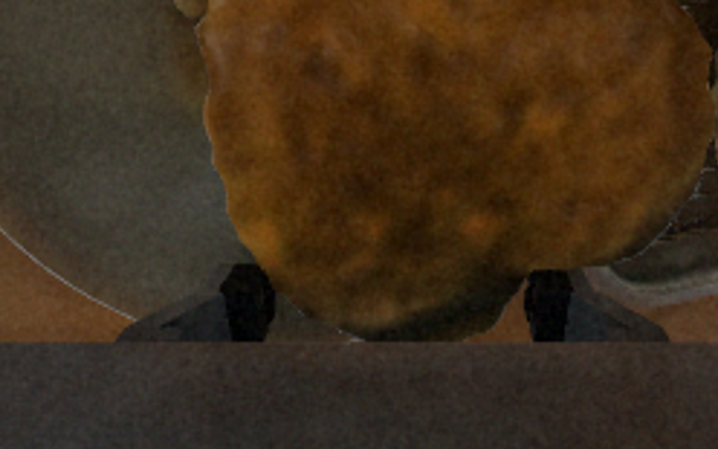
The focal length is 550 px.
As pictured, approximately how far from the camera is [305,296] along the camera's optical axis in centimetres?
16.0

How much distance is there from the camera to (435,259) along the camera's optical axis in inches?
5.89

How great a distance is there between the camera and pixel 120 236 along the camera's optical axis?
23.9cm

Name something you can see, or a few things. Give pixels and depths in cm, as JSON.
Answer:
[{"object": "heart cake", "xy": [537, 82], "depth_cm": 12.4}]

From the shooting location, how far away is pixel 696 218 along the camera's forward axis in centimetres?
23.6

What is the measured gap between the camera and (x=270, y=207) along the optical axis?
14.8 centimetres

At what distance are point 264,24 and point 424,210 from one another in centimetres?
5.9

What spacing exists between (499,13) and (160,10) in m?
0.16

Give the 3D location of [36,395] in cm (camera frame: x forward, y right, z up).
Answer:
(10.6, -5.7, -3.1)

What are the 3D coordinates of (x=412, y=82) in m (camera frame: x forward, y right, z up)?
(0.128, 0.013, 0.033)

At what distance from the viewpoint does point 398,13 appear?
12.3 centimetres

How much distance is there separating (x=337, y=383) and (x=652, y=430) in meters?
0.06

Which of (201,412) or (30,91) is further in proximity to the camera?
(30,91)

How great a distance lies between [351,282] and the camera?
0.511 feet

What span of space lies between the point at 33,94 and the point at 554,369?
0.690 ft

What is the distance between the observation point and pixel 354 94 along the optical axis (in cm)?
13.0
